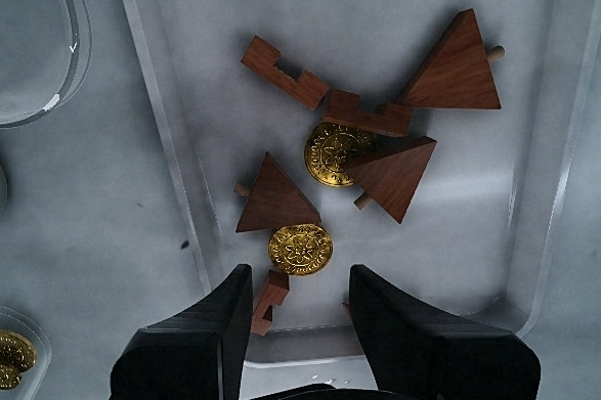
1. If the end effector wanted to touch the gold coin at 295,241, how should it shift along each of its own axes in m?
Left: 0.001 metres, then up: 0.011 metres, then forward: 0.024 metres.
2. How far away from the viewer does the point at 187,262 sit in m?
0.171 metres.
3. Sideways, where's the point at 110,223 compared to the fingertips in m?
Left: 0.102 metres.
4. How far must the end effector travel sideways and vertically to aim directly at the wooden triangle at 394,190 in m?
Right: 0.044 metres, then up: 0.043 metres.
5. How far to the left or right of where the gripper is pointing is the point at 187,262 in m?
Left: 0.062 metres.
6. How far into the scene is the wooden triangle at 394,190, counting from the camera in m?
0.139 metres.
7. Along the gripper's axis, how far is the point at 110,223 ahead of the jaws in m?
0.031 metres.
